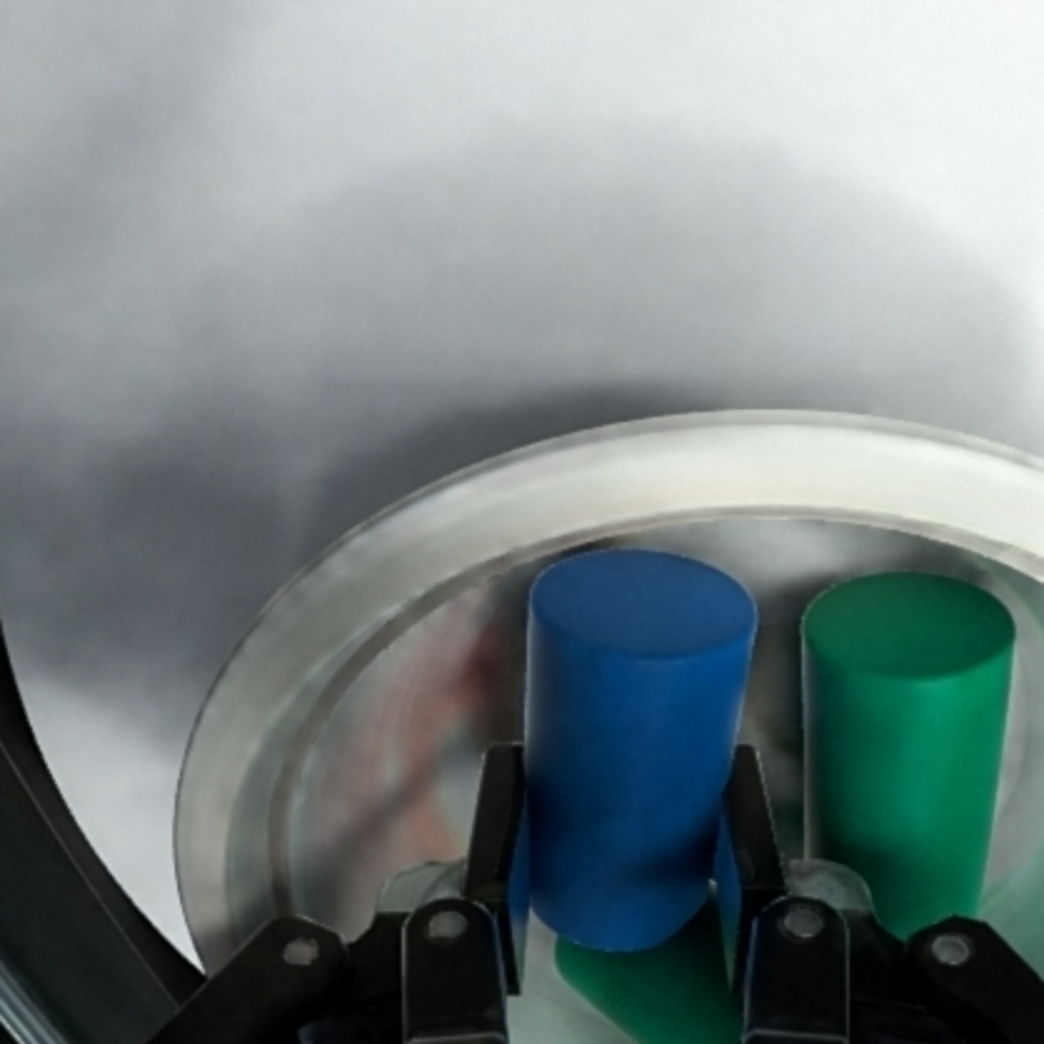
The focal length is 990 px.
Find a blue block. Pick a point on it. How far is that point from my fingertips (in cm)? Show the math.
Where the fingertips would meet: pixel (622, 786), depth ≈ 16.4 cm
Blue block: pixel (660, 623), depth ≈ 13.3 cm
Forward = object depth - fingertip depth = 13.3 - 16.4 = -3.1 cm
Right of the fingertips ≈ 0.5 cm
Down from the fingertips ≈ -2.8 cm
Total distance = sqrt(forward^2 + right^2 + down^2) = sqrt((-3.1)^2 + 0.5^2 + (-2.8)^2) = 4.2 cm
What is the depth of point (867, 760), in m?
0.132
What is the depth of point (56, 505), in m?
0.164
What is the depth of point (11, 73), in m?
0.126
